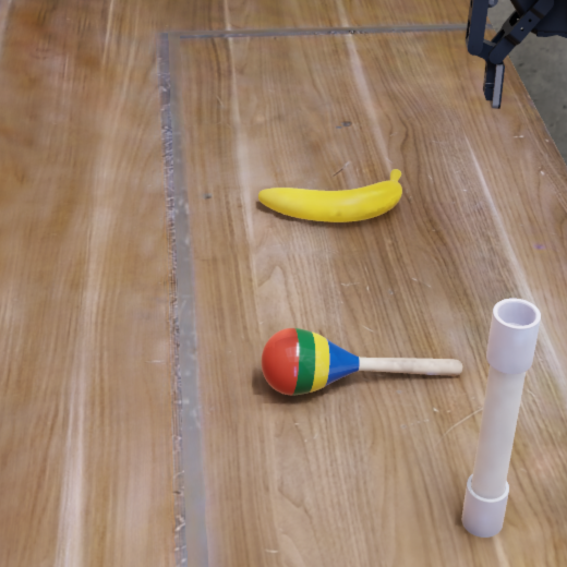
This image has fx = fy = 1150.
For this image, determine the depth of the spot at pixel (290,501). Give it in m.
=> 0.968 metres
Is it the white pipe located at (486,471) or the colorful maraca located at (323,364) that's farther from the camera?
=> The colorful maraca
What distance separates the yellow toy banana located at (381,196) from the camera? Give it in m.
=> 1.274 metres
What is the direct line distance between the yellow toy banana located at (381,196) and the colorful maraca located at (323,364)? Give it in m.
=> 0.300 metres
